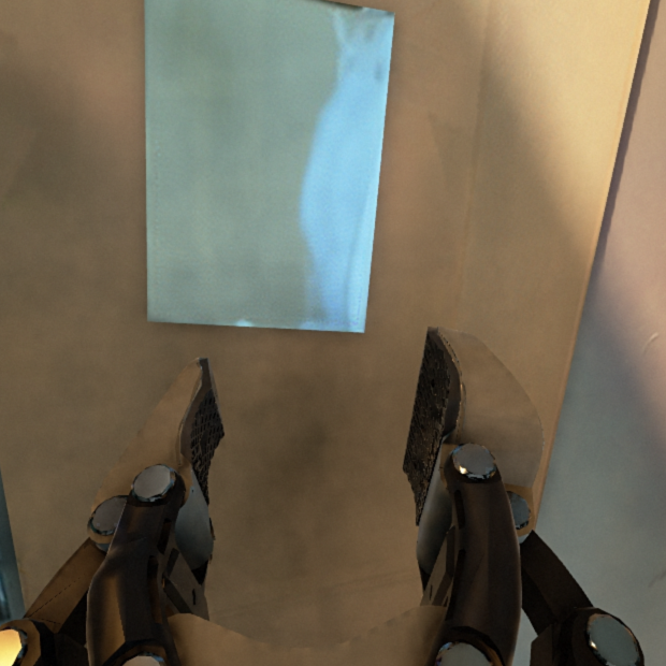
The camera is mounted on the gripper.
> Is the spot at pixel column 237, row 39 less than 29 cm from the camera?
yes
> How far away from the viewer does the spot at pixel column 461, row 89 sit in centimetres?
16.6 cm
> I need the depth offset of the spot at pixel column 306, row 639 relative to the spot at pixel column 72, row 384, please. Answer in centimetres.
5.3 cm
